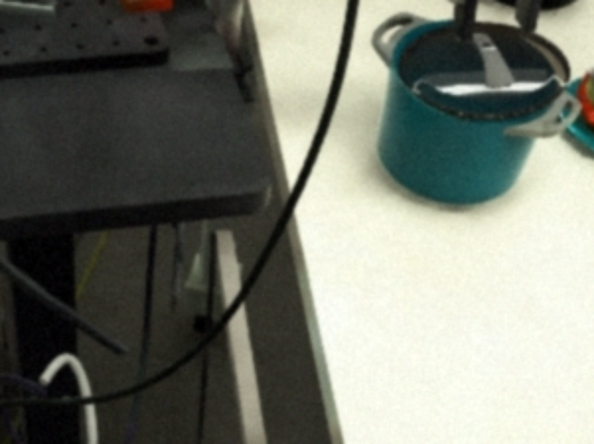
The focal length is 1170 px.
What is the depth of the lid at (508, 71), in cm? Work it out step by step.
Actual size ≈ 11.2 cm
Edges: (399, 71), (569, 71)
Apparent size = 569 - 399 = 170 px
Depth = focal length * actual size / apparent size = 1170 * 11.2 / 170 = 77.1 cm
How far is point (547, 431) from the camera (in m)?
0.70
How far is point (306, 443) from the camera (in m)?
1.62
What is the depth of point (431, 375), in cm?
72.2
